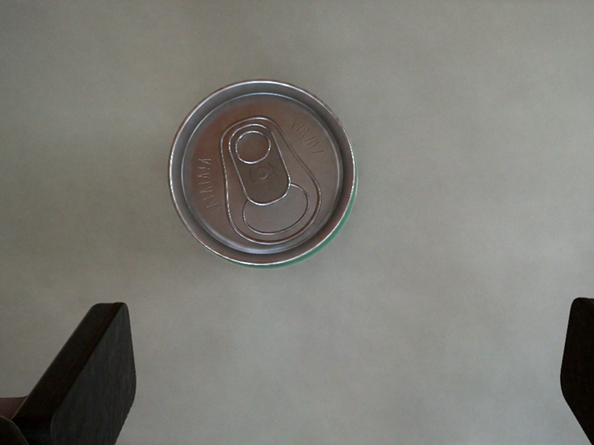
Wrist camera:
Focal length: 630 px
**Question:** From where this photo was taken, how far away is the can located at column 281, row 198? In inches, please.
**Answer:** 7.2 in

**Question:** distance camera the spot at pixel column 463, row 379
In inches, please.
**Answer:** 11.0 in

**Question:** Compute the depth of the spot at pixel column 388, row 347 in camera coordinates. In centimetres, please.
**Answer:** 28.1 cm

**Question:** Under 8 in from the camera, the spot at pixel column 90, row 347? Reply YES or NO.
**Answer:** YES

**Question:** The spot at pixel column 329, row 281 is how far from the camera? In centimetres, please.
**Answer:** 28.3 cm

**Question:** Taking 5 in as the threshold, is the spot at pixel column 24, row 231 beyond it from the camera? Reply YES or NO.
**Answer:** YES

